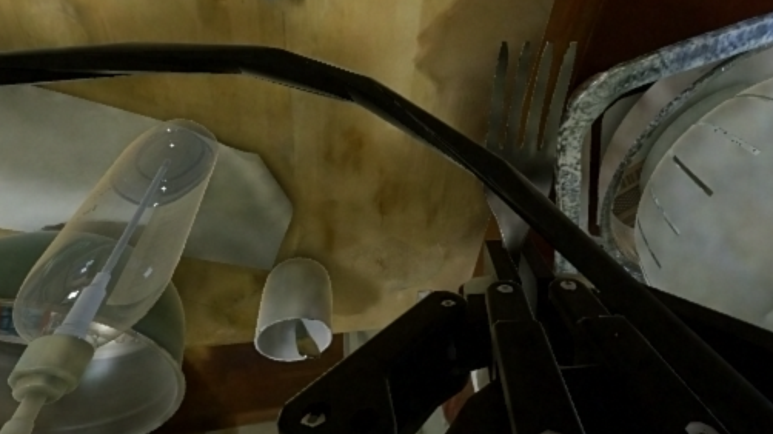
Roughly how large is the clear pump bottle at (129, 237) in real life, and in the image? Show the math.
True span ≈ 19.3 cm
Edge pixels: (56, 333), (210, 134)
Apparent span = √((210 - 56)² + (333 - 134)²) = 252 px
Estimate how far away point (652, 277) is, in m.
0.26
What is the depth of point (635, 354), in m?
0.09
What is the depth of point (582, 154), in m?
0.30
